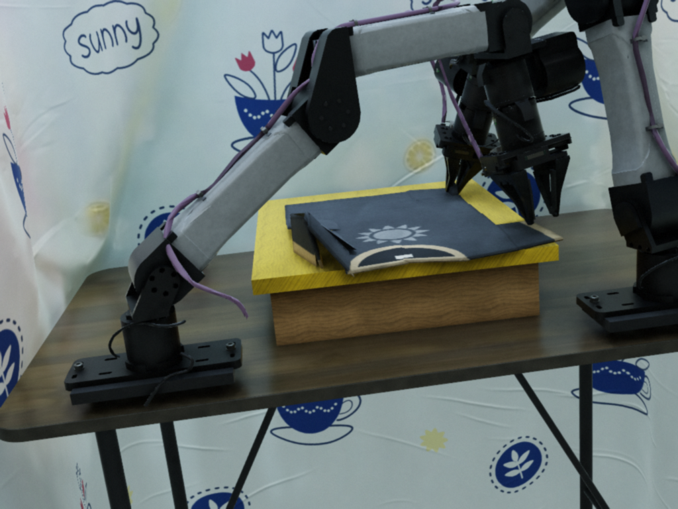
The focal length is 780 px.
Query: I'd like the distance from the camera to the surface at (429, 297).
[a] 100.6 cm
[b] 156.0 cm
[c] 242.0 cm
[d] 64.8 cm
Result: a
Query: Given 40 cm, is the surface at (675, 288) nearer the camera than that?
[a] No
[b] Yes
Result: a
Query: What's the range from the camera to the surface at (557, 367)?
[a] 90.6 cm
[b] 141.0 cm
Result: a
